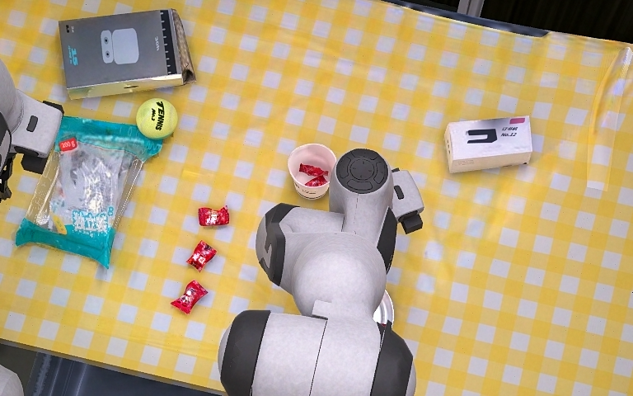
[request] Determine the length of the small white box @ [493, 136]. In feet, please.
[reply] 0.4 feet.
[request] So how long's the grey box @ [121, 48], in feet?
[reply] 0.7 feet.
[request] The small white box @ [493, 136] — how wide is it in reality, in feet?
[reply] 0.3 feet.
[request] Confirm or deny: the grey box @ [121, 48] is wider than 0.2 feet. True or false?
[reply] True.
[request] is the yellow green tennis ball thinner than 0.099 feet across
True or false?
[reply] False.
